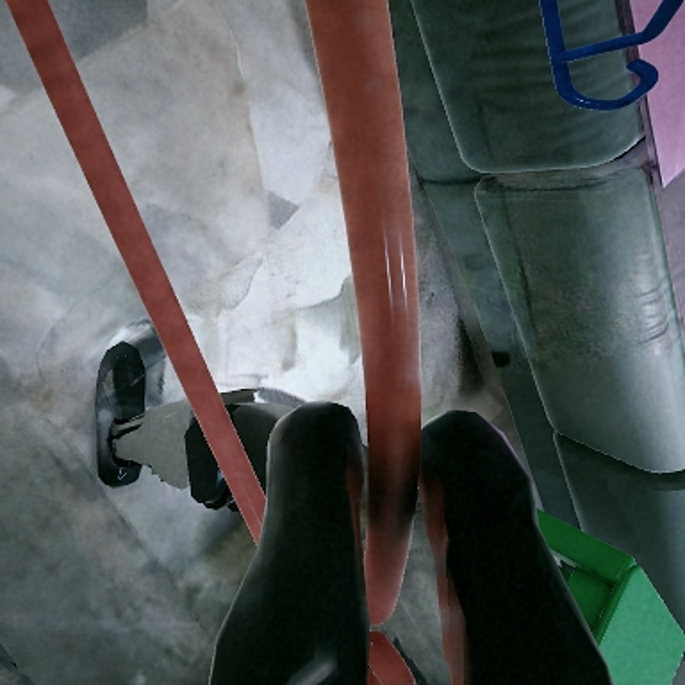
> Measure the gap from the fingertips to the blue hanger at pixel column 552, row 9. Answer in centimetres.
23.1 cm
